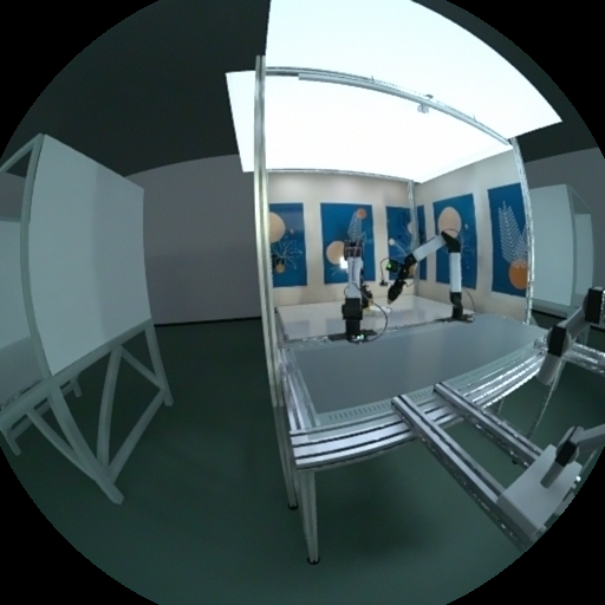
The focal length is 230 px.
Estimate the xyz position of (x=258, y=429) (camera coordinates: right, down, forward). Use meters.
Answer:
(-0.305, 0.873, 1.403)

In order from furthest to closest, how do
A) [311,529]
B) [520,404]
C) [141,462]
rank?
[520,404]
[141,462]
[311,529]

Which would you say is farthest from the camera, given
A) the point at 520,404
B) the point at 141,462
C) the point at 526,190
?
the point at 520,404

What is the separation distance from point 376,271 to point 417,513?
163.0 centimetres

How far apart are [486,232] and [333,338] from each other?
112.3 cm

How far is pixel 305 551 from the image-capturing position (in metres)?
0.55

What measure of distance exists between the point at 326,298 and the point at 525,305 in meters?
1.33

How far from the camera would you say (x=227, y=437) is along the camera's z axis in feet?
4.27

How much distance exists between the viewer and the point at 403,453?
106.5cm

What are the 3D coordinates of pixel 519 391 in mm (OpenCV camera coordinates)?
(1886, 776, 1265)

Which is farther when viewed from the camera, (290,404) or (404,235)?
(404,235)

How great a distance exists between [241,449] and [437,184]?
2.26 meters

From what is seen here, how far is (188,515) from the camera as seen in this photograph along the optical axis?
26.31 inches

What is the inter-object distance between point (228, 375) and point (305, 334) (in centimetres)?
158.1

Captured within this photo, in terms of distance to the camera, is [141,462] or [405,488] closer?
[405,488]

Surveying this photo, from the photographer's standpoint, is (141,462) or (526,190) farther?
(141,462)

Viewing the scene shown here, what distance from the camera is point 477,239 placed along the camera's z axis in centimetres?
109.6

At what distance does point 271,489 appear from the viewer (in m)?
0.90

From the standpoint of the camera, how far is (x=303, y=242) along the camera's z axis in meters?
1.60

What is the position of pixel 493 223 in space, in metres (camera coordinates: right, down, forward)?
(1.096, -0.451, 0.952)

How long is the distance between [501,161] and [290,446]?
1.93 meters

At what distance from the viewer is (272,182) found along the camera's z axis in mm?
1489

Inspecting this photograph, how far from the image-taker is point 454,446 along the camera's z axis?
0.837 feet
